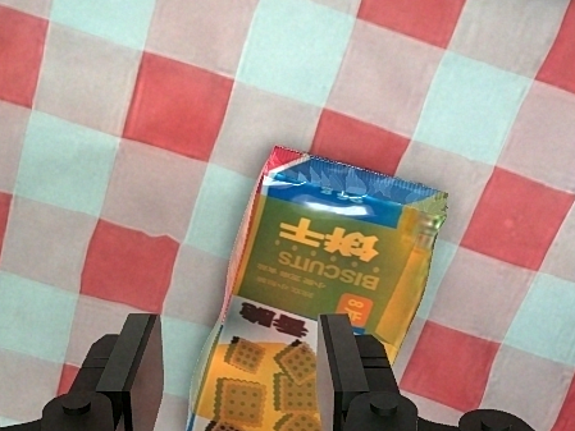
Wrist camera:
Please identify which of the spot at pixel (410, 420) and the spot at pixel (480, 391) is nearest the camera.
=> The spot at pixel (410, 420)
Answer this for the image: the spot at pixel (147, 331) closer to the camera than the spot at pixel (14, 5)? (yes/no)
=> Yes
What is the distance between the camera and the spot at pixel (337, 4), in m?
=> 0.322 meters
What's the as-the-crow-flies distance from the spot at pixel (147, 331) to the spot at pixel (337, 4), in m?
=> 0.201 meters
